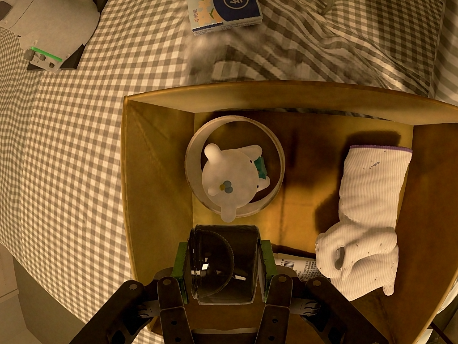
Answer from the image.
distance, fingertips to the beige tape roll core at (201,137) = 97 millimetres.
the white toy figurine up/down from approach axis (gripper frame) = Up: 59 millimetres.
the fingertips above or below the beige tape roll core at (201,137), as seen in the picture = Below.
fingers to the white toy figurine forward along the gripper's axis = 13 millimetres.
